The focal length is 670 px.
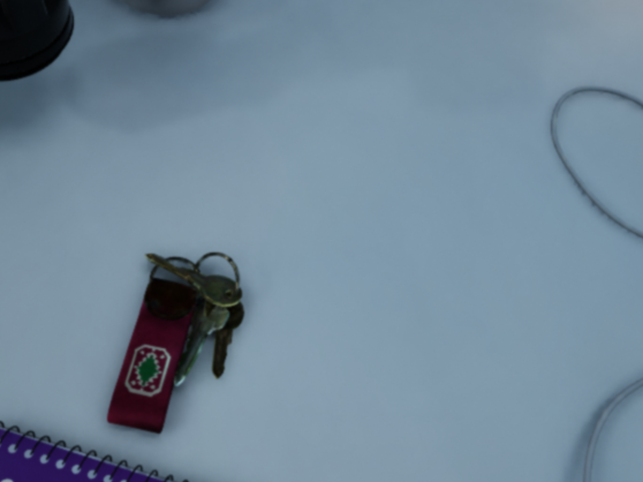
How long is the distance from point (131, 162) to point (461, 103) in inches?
9.29

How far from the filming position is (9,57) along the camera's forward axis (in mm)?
333

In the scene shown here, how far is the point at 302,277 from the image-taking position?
15.52 inches

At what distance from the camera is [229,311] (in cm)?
36.9

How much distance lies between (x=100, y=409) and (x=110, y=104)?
19.9 centimetres

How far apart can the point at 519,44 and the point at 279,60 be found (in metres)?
0.192

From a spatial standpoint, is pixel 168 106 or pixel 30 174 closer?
pixel 30 174

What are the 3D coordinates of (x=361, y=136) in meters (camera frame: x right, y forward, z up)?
(0.027, 0.453, 0.071)

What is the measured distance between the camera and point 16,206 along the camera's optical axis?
1.253 ft

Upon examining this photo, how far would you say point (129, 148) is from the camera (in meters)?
0.415

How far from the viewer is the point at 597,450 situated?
37.7cm

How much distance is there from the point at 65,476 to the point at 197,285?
116 millimetres

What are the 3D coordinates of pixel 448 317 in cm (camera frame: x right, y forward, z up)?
(7.6, 39.9, -4.6)

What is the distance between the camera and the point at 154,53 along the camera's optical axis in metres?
0.456

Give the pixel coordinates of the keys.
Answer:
(164,302)

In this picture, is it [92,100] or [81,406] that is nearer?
[81,406]

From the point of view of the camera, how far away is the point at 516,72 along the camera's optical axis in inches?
20.07
